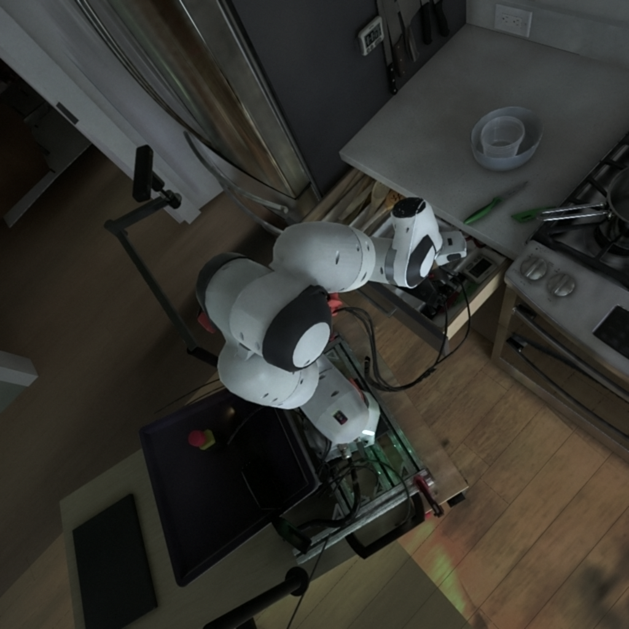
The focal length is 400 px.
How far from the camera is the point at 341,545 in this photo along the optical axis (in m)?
1.068

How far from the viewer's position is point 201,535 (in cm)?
101.8

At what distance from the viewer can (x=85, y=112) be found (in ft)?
6.409

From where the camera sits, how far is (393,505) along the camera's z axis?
1032 mm

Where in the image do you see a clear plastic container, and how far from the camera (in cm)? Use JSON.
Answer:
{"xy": [509, 134], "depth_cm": 112.4}

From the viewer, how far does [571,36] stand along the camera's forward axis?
1.154 m

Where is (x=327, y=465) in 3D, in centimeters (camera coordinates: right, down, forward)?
(3.5, 40.4, 107.6)

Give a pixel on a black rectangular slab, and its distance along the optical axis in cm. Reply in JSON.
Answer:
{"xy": [104, 546], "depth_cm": 126.7}

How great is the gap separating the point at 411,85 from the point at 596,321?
37.47 inches

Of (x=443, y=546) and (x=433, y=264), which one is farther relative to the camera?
(x=443, y=546)

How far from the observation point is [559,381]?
1.370 meters

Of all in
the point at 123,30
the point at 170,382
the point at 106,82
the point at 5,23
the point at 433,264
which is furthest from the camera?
the point at 170,382

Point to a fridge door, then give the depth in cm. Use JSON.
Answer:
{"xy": [191, 26], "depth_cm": 85.7}

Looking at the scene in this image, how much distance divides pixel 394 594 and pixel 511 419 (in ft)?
2.797

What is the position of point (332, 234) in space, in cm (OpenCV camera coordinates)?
(2.5, -11.3, 56.7)

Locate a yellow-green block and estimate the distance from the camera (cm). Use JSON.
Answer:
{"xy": [210, 443], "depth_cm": 103.3}

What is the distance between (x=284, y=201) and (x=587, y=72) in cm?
98.3

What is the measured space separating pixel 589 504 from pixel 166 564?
1.501 metres

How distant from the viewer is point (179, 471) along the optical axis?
3.623 feet

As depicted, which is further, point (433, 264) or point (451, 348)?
point (451, 348)

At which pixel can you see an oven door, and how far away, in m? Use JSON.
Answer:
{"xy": [523, 359], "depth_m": 1.344}

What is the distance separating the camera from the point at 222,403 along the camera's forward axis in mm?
1140
